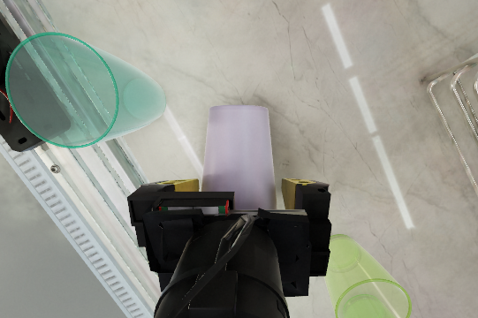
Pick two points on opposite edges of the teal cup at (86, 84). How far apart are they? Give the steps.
Actual size ≈ 7.8 cm
Edge pixels: (56, 145), (104, 50)
Size in pixels = √((104 - 56)² + (145 - 50)²) = 106 px
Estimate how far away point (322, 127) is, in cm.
22.7
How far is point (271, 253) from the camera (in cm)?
9.8
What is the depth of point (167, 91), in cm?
22.2
